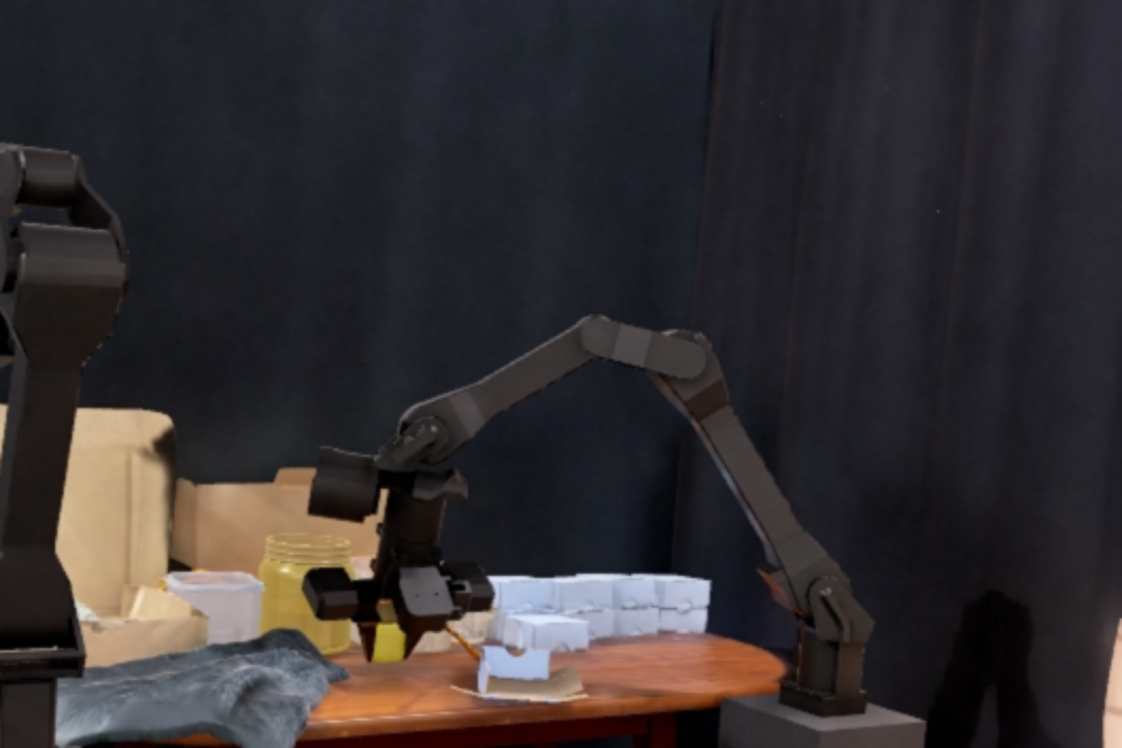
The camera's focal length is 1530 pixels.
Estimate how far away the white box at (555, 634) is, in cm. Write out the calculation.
Actual span ≈ 9.8 cm
Edges: (501, 634), (588, 634)
Apparent span = 588 − 501 = 87 px
Distance = focal length × actual span / apparent span = 1530 × 9.8 / 87 = 172.3 cm
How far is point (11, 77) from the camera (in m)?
1.65
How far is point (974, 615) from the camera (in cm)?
173.4
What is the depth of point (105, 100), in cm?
169.5
